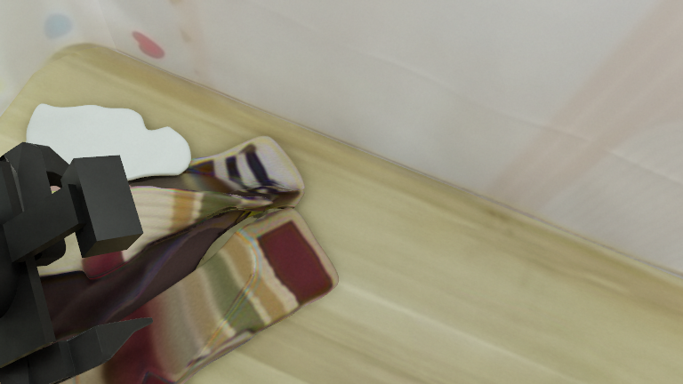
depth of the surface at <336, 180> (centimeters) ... 52
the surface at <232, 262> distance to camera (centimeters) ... 48
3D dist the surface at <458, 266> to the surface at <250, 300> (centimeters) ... 19
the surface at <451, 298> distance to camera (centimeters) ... 48
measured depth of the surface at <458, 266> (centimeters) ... 50
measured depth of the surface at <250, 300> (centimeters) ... 46
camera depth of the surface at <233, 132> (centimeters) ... 53
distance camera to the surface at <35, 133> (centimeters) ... 51
